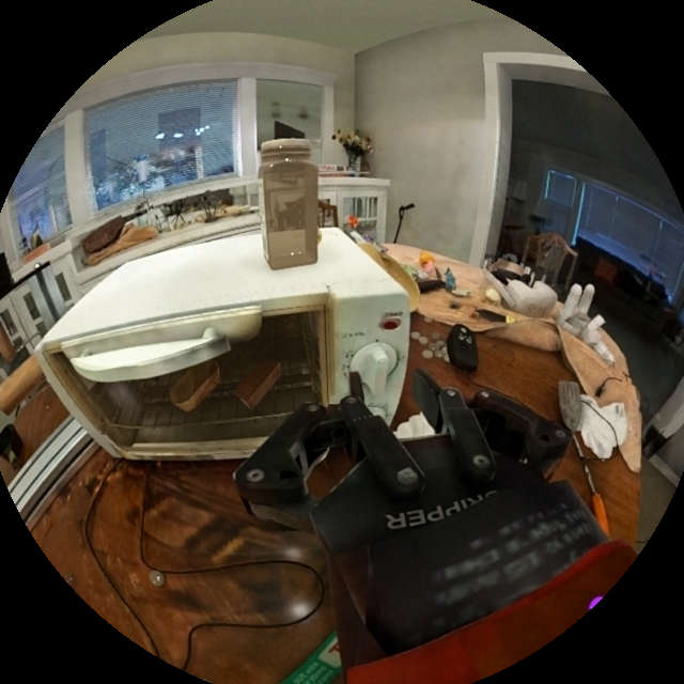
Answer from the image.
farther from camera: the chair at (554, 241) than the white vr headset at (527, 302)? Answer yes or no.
Yes.
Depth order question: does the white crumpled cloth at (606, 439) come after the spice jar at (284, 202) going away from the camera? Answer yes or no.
Yes.
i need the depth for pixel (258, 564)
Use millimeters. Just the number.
166
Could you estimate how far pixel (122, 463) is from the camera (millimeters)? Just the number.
226
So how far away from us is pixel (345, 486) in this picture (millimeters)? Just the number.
72
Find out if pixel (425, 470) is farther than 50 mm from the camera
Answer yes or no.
Yes.
